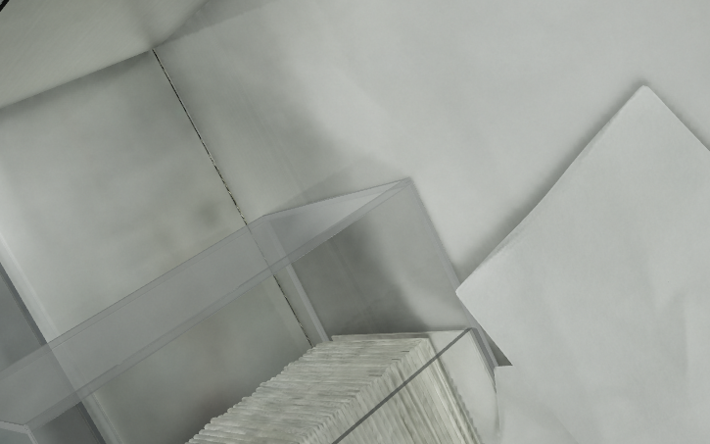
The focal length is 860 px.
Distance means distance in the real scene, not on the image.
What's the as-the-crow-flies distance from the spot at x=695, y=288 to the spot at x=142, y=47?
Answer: They're about 26.1cm apart.
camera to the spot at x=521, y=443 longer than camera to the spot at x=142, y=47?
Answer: No
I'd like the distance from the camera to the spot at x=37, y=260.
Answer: Looks like 36.8cm.
